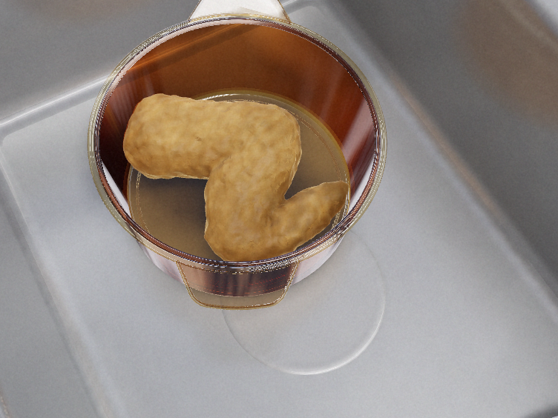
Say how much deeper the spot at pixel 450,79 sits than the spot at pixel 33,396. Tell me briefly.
Around 71 millimeters deeper.
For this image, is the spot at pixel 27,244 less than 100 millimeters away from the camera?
No.
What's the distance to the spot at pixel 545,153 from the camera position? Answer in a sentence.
It's about 188 millimeters away.
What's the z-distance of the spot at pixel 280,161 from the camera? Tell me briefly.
Roughly 199 millimeters.
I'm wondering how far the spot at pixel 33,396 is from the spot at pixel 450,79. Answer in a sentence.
It comes to 156 millimeters.
